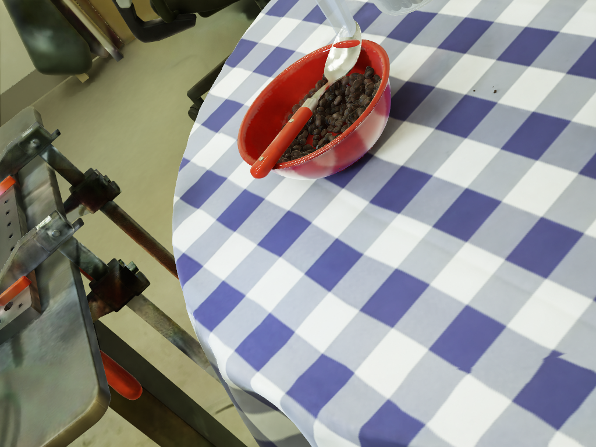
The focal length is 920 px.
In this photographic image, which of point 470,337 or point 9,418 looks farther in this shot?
point 9,418

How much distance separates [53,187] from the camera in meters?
1.00

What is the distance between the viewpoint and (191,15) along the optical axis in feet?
7.25

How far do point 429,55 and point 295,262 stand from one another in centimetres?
25.3

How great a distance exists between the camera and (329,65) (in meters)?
0.88

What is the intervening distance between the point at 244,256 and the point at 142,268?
156.0cm

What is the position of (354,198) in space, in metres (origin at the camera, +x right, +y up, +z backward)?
(0.049, 0.022, -0.808)

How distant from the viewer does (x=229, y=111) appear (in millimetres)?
1037

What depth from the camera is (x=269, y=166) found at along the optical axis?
2.622 ft

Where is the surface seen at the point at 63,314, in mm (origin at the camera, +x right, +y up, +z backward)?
(-208, -81, -815)

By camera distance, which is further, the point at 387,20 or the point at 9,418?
the point at 387,20

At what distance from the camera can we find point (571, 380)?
57.0 cm

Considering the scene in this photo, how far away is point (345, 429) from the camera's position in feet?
2.12

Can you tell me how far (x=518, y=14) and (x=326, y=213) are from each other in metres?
0.26

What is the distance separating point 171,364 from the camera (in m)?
2.04

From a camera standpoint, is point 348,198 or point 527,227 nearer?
point 527,227

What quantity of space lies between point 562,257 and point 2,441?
46.0 centimetres
